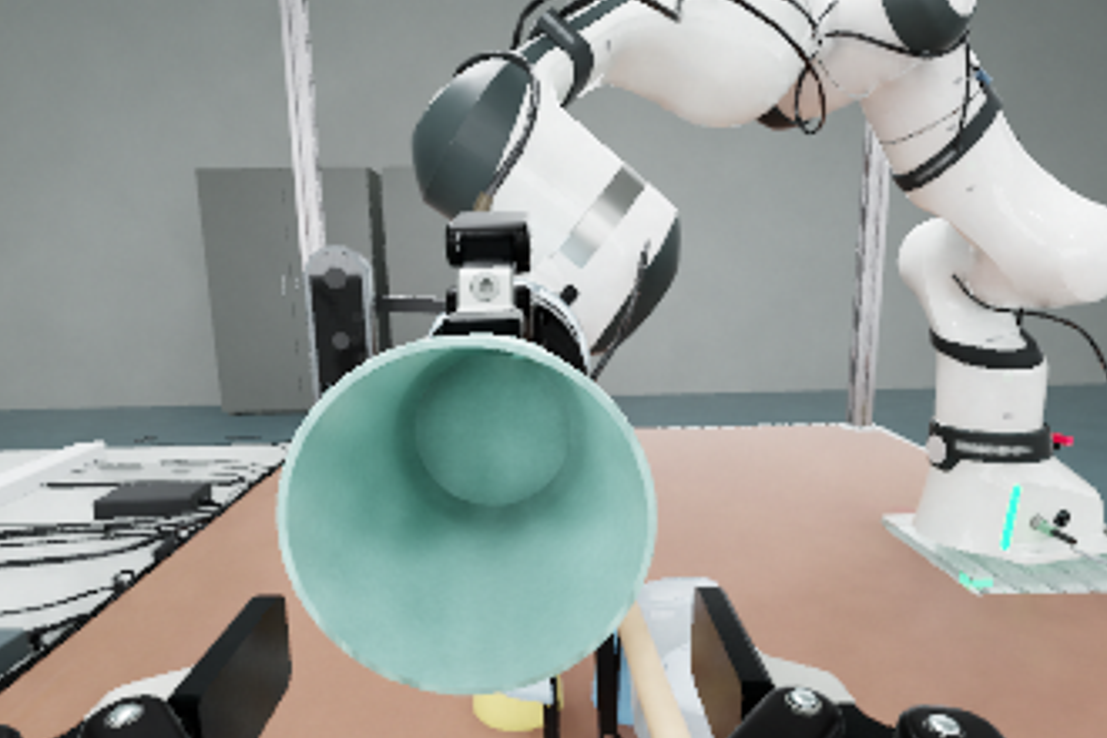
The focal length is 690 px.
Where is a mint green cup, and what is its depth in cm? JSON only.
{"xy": [431, 464], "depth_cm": 21.2}
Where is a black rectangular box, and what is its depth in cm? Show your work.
Location: (172, 494)
Opposite edges: (91, 503), (197, 498)
Size in pixels = sqrt((197 - 91)**2 + (503 - 498)**2) = 106 px
Real size ~ 15.1 cm
Depth = focal length * real size / size in pixels = 690 * 15.1 / 106 = 98.3 cm
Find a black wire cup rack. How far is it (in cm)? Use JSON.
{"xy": [635, 649], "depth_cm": 31.6}
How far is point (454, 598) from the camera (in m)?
0.171
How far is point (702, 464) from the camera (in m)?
1.234
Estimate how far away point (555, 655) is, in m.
0.144
